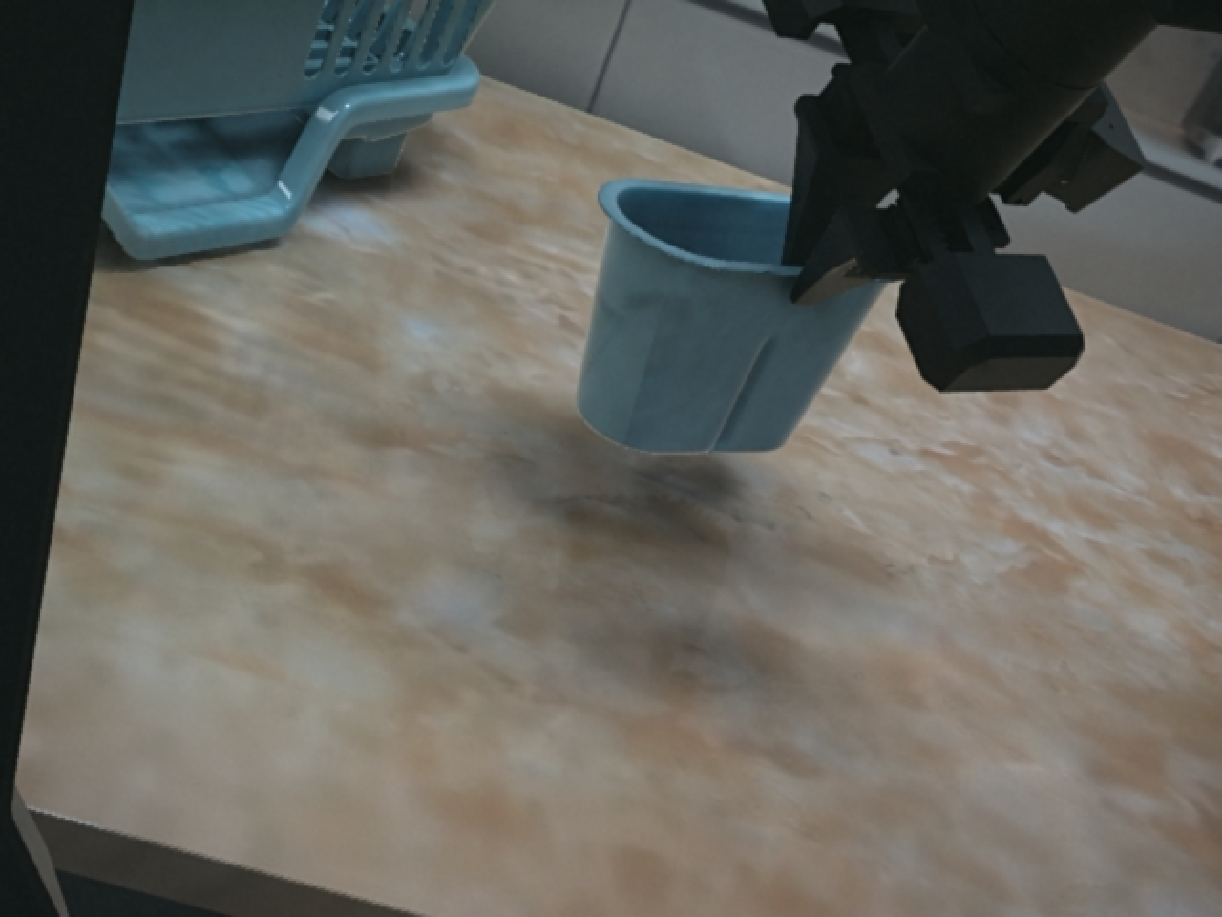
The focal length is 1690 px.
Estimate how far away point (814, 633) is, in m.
0.690
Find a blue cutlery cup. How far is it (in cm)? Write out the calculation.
Pixel: (671, 310)
Endpoints: (723, 452), (753, 191)
Size in pixels = √((753 − 723)² + (452 − 191)²) = 263 px
Real size ≈ 11.2 cm
Depth = focal length × real size ÷ size in pixels = 1690 × 11.2 ÷ 263 = 72.0 cm
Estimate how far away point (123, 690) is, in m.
0.523
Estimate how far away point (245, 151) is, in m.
0.813
